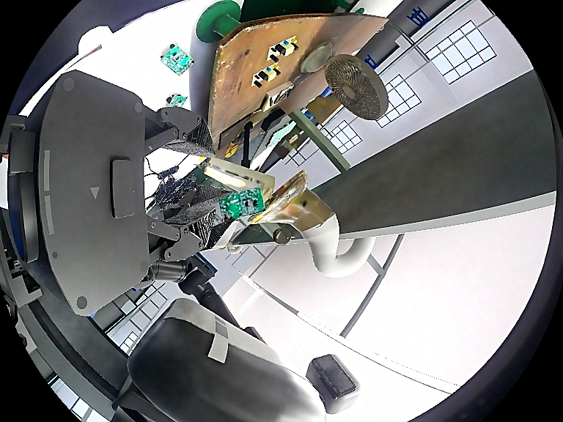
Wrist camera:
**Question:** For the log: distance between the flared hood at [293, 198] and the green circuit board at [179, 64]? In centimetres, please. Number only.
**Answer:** 31.7

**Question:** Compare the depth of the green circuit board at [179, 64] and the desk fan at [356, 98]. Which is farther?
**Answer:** desk fan

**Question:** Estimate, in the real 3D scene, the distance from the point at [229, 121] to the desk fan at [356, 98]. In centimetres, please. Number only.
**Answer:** 27.6

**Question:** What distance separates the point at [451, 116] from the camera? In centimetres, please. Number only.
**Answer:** 40.1

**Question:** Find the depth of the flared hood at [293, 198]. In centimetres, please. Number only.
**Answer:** 39.9

